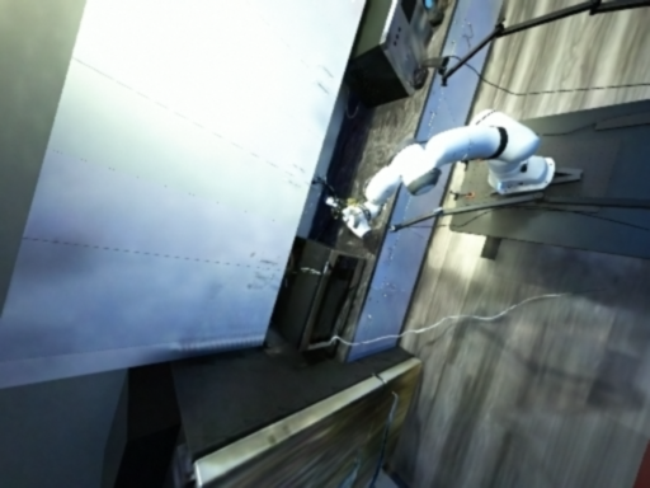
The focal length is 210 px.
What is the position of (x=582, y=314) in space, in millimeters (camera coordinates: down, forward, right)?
(432, 1262, 1577)

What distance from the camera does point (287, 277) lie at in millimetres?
1379

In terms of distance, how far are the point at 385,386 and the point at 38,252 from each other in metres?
1.687

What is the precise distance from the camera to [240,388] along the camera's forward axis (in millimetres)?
938

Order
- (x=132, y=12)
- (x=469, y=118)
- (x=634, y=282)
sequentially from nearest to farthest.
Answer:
1. (x=132, y=12)
2. (x=634, y=282)
3. (x=469, y=118)

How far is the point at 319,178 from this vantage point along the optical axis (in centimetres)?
161.1

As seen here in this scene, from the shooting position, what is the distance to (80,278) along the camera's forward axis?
0.684 meters

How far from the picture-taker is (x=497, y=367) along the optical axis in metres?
1.475

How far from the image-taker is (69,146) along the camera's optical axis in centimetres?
61.1

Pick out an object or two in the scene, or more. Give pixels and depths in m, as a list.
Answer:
- white panel (156, 139): 0.733 m

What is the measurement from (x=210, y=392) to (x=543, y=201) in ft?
4.543

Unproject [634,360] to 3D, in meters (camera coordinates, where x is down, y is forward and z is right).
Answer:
(0.628, 1.113, 1.672)

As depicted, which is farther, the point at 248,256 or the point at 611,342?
the point at 611,342

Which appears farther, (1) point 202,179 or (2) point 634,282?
(2) point 634,282

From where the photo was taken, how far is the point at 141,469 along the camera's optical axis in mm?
671

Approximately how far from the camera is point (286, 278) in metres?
1.386

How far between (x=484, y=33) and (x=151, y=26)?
240.4 cm

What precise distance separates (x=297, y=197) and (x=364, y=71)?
936 millimetres
